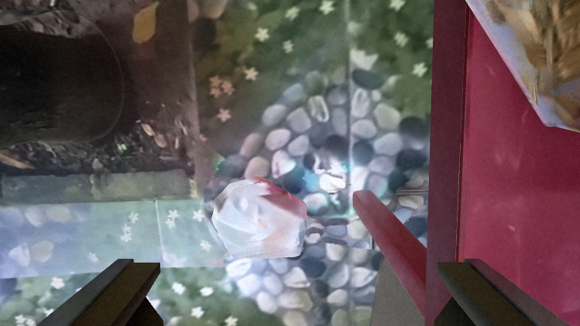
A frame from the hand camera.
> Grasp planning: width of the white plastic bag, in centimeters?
15.9
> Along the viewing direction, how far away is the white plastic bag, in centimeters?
63.1
